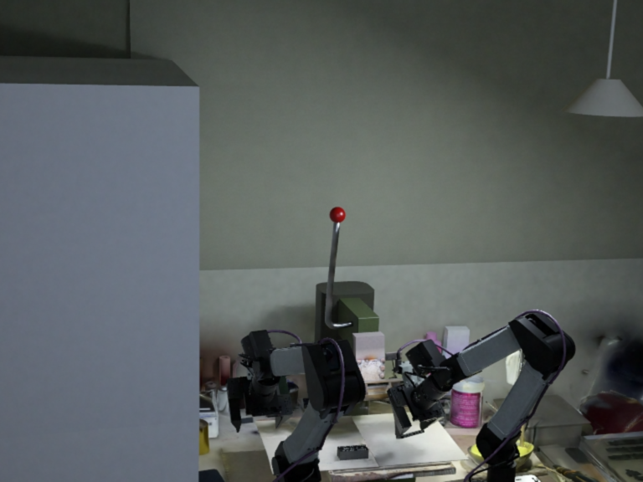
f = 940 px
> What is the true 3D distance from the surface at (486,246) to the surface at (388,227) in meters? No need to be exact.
0.3 meters
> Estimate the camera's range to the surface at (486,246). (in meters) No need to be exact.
2.9 meters
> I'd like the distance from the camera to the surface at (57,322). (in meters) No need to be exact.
1.6 meters
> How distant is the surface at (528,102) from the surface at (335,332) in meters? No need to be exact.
0.9 meters
